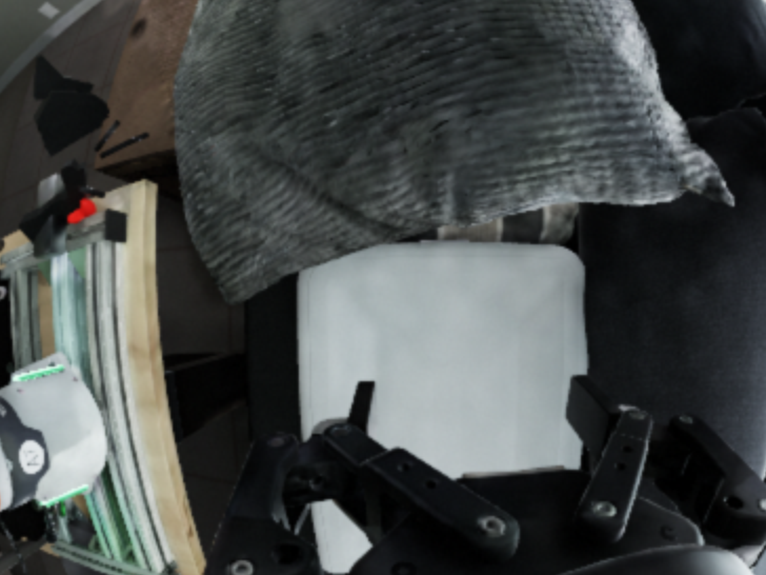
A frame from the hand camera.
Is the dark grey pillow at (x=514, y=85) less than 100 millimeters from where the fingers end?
no
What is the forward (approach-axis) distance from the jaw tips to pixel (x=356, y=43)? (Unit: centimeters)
20.0 centimeters
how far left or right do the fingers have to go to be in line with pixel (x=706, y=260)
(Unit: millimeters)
right by 312 millimeters
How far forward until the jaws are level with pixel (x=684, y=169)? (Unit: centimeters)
9.9 centimeters
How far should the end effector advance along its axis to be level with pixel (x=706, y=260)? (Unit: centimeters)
19.6 centimeters
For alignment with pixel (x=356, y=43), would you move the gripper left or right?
left
